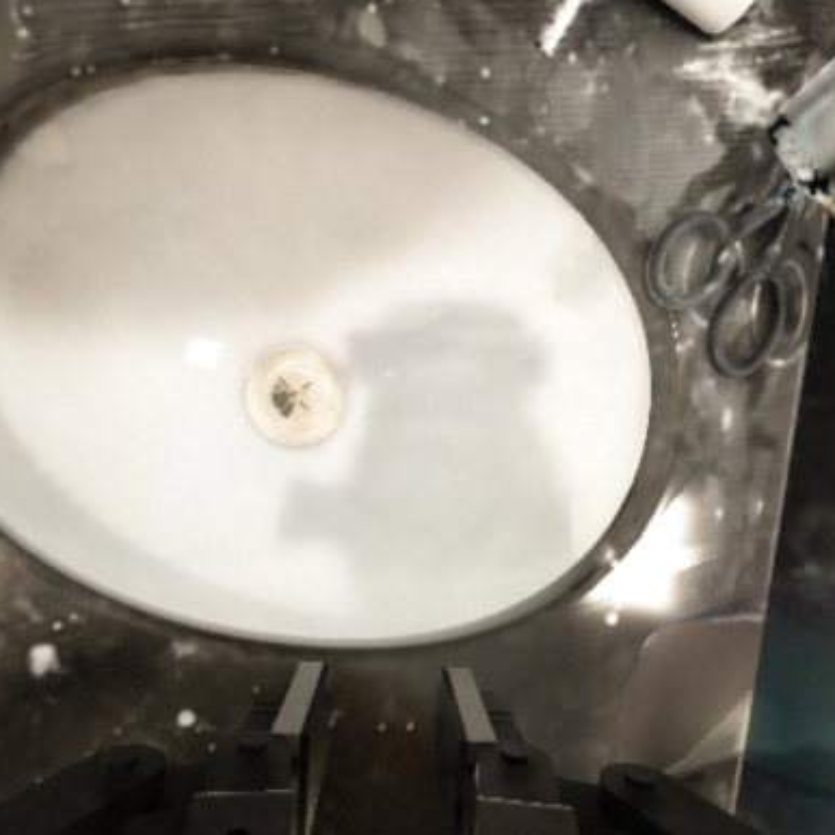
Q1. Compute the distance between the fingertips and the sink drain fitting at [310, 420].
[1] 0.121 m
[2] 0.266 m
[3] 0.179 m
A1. 2

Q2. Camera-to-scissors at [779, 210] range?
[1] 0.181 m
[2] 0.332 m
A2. 2

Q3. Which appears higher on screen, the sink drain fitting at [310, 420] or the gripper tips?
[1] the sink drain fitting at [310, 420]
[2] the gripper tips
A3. 1

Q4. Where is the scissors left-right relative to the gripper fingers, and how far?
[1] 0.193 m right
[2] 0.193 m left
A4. 1

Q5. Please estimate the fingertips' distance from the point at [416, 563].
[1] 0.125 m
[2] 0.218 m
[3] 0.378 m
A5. 2

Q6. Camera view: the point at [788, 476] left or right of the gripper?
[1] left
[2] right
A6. 2

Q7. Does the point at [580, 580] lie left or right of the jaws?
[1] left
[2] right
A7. 2

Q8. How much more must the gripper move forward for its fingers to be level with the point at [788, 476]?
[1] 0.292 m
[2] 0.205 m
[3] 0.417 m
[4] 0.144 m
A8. 2

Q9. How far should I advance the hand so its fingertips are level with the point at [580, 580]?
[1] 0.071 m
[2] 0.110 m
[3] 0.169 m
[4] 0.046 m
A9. 3

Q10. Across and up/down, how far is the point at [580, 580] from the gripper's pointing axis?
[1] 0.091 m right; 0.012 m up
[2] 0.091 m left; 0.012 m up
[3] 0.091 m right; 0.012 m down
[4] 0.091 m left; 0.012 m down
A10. 3

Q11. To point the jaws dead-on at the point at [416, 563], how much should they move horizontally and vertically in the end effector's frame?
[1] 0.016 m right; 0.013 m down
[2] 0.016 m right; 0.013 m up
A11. 1

